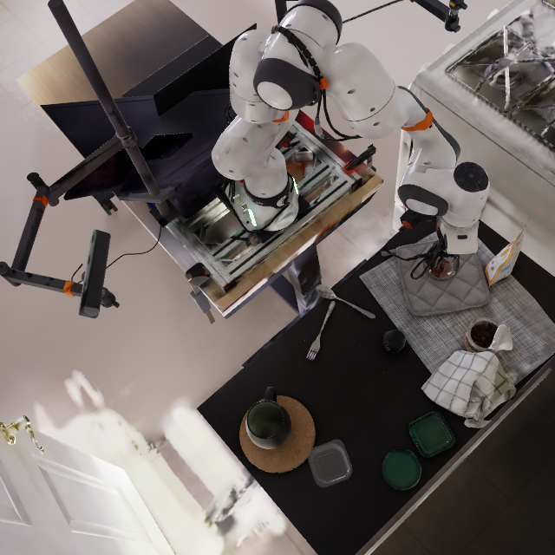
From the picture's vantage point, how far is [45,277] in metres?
1.263

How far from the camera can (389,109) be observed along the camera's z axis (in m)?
1.105

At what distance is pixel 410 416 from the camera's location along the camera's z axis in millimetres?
1473

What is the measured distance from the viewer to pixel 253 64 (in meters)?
1.136

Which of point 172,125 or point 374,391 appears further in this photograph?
point 172,125

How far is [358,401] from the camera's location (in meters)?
1.503

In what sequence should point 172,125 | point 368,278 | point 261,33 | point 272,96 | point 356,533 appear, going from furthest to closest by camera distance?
point 172,125, point 368,278, point 356,533, point 261,33, point 272,96

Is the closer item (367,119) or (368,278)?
(367,119)

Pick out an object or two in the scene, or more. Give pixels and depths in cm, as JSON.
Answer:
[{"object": "silver spoon", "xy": [325, 290], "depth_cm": 163.9}, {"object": "round green lid", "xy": [395, 471], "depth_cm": 142.1}, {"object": "small clear plastic tub", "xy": [324, 457], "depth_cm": 145.3}, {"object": "black mug", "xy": [264, 424], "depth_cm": 148.9}, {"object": "open can", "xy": [499, 335], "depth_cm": 146.0}, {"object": "checked white towel", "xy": [463, 378], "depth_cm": 143.9}]

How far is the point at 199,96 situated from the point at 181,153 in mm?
210

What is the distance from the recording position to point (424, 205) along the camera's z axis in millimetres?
1272

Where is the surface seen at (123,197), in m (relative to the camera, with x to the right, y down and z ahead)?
(-0.421, -0.219, 1.688)

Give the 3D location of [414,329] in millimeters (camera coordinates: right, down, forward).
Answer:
(349, 131, 1566)

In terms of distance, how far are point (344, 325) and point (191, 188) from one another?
588 mm

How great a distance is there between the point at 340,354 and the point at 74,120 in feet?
3.433

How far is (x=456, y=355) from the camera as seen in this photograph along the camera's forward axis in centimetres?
151.0

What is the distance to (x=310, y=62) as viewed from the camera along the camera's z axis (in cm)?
105.3

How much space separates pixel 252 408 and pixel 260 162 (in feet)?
1.847
